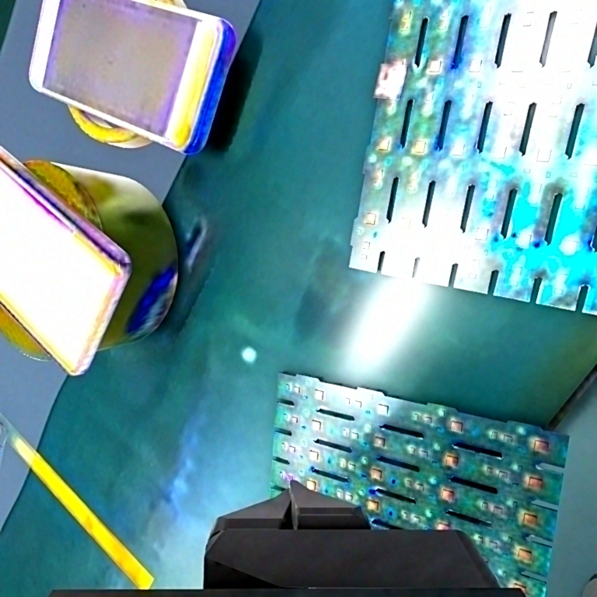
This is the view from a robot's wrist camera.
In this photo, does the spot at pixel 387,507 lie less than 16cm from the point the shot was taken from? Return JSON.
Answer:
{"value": false}
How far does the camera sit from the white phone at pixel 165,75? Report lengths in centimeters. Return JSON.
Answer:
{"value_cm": 23.7}
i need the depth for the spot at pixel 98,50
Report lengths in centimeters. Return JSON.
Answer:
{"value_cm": 25.6}
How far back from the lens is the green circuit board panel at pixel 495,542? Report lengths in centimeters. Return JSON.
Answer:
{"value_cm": 20.4}
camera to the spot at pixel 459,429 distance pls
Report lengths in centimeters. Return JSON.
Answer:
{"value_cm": 20.6}
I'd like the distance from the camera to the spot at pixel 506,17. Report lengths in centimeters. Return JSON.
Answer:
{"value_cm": 18.9}
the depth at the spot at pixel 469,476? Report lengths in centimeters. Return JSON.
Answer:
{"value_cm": 20.7}
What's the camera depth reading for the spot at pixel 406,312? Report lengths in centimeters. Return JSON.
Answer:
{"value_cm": 21.7}
